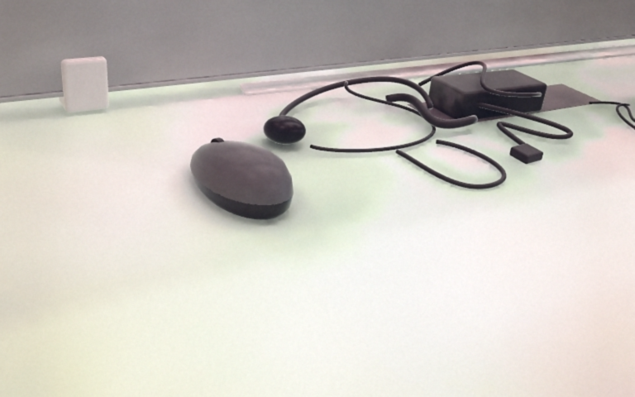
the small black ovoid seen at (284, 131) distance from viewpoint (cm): 62.5
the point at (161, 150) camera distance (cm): 61.2
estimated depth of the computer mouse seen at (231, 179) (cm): 51.4
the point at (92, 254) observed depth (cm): 46.5
